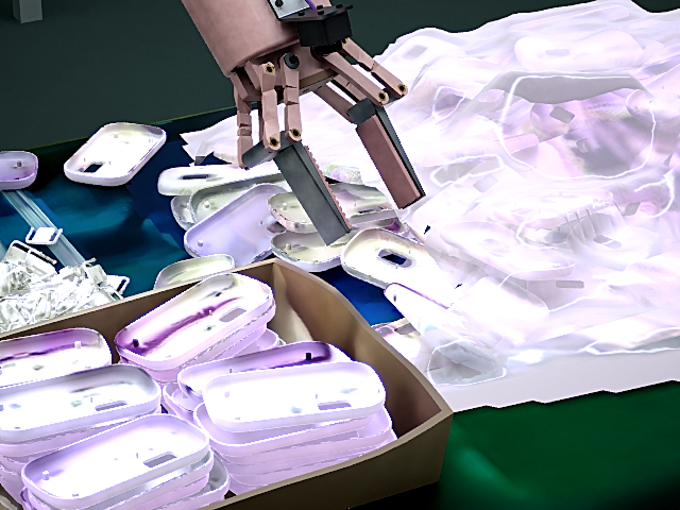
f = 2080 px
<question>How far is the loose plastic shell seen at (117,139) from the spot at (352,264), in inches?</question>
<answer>10.5</answer>
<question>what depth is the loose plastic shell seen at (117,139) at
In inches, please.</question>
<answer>56.8</answer>
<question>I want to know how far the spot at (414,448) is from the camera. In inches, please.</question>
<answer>39.9</answer>
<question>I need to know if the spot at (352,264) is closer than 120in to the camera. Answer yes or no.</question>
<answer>Yes</answer>
